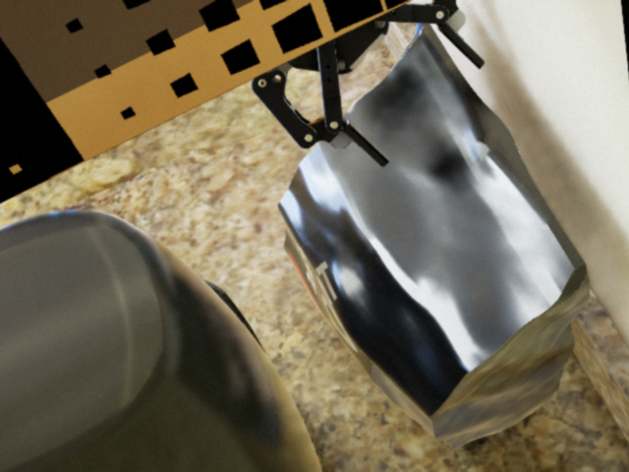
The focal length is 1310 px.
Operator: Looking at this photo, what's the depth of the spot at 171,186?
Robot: Approx. 129.5 centimetres
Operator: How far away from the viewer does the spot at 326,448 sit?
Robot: Approx. 109.7 centimetres
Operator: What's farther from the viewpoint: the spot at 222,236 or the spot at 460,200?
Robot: The spot at 222,236
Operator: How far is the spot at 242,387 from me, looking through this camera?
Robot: Approx. 87.9 centimetres
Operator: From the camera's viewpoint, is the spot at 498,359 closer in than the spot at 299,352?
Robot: Yes
